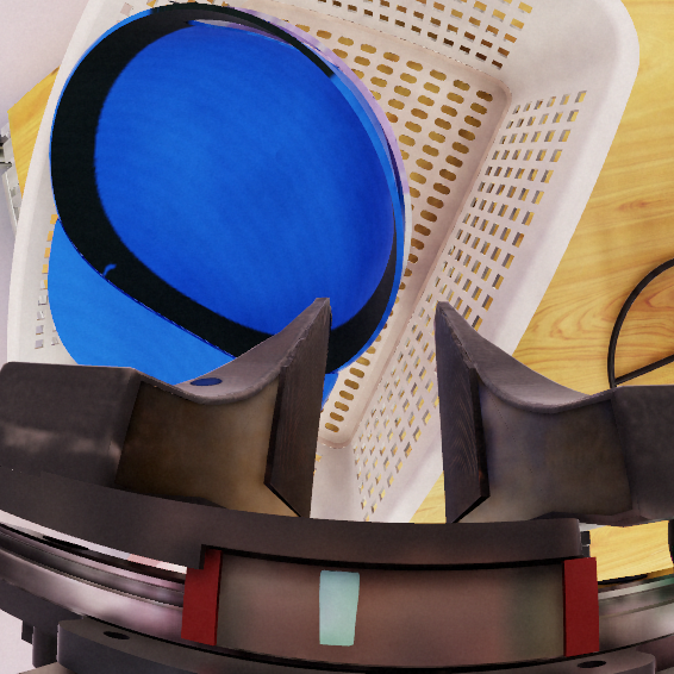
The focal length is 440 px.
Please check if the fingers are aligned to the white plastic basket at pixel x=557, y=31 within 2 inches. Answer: Nope.
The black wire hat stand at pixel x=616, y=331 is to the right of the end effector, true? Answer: Yep.
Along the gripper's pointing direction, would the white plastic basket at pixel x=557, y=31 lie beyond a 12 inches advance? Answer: Nope.
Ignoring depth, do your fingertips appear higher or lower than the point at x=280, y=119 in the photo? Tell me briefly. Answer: The fingertips are lower in the photo.
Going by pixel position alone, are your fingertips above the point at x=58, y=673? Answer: Yep.
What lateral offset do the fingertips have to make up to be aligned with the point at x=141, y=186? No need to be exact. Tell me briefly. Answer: Should be 6 inches left.
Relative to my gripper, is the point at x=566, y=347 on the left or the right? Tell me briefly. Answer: Easy: right.
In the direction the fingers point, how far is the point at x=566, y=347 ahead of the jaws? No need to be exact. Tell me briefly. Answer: Roughly 2 inches.
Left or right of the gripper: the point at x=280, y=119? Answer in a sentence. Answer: That's left.
